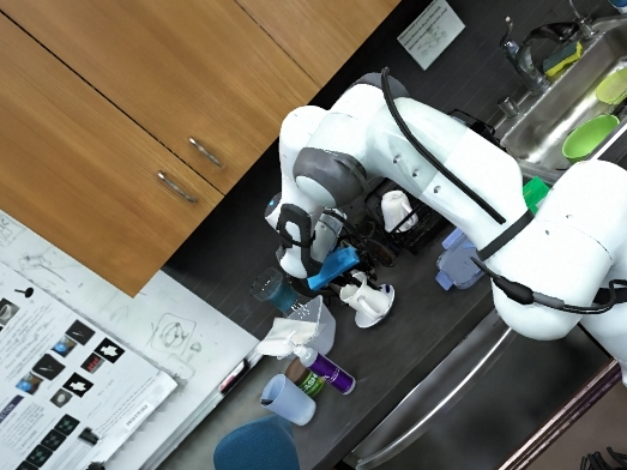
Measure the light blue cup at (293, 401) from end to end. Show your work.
Real size ≈ 13.8 cm
Edge pixels: (266, 387), (314, 412)
Size in the image = √((314 - 266)² + (412 - 387)²) = 54 px
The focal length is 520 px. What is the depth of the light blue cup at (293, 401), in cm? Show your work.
Depth = focal length × real size / size in the image = 520 × 13.8 / 54 = 132.9 cm
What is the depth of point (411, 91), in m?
1.574
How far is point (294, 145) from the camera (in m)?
0.792
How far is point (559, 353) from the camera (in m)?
1.216
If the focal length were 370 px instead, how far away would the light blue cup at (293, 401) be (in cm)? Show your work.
Depth = focal length × real size / size in the image = 370 × 13.8 / 54 = 94.6 cm
